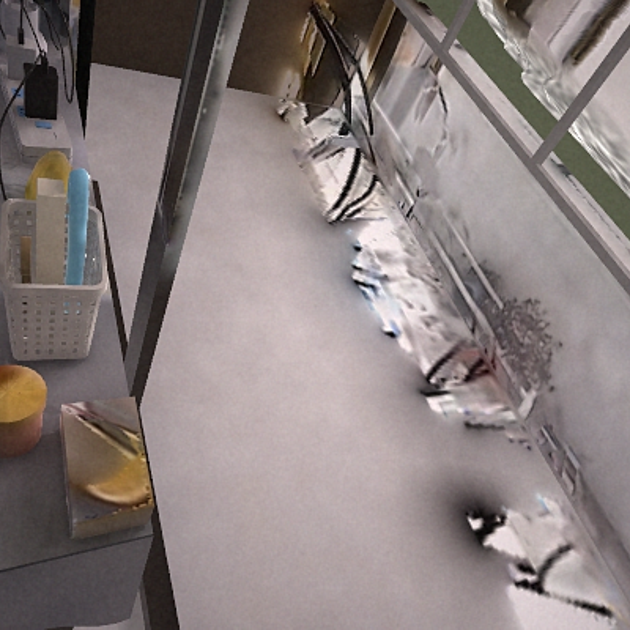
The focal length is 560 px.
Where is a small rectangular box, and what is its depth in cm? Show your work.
Pixel: (103, 507)
Opposite edges: (98, 400), (113, 530)
Apparent size = sqrt((113 - 98)^2 + (530 - 400)^2) = 131 px
Real size ≈ 11.6 cm
Depth = focal length * real size / apparent size = 560 * 11.6 / 131 = 49.6 cm
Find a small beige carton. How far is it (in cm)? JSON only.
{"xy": [48, 194], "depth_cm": 49.1}
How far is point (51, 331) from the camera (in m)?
0.530
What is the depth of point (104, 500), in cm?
46.6
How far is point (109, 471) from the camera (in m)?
0.482
